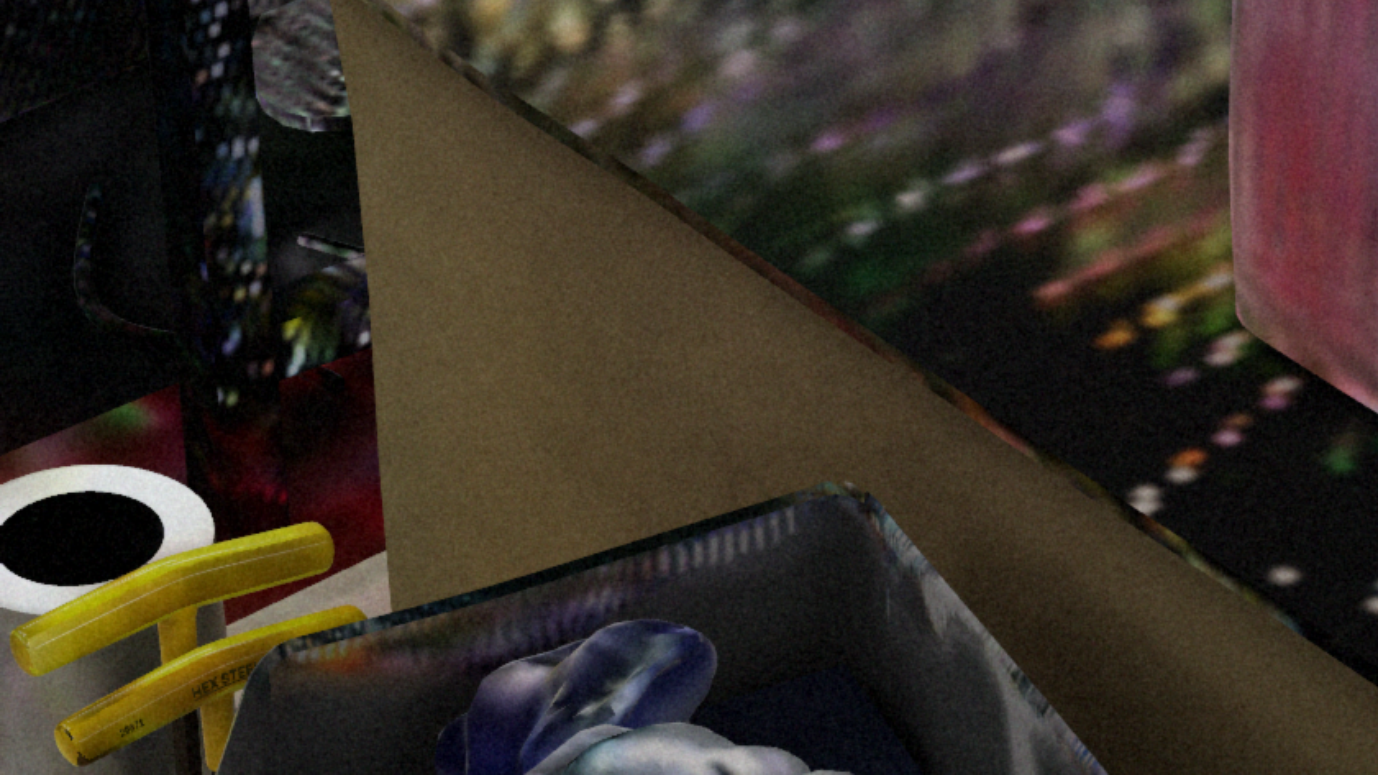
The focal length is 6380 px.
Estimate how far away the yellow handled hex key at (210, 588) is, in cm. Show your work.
Real size: about 12.4 cm
Endpoints: (28, 674), (329, 532)
Size in the image = sqrt((329 - 28)^2 + (674 - 532)^2) = 333 px
Depth = focal length * real size / size in the image = 6380 * 12.4 / 333 = 237.6 cm
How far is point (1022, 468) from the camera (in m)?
2.13
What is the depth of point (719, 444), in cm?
229.7
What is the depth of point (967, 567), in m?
2.19
